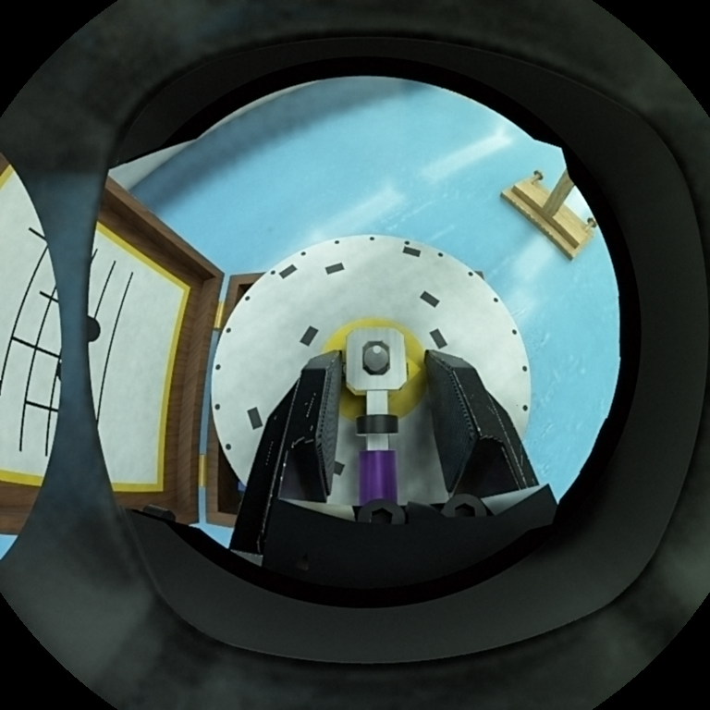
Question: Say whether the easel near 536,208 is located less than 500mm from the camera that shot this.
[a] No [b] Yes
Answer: [b]

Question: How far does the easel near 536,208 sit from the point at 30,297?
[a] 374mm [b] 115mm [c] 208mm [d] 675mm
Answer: [a]

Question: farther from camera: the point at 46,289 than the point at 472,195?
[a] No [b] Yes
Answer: [a]

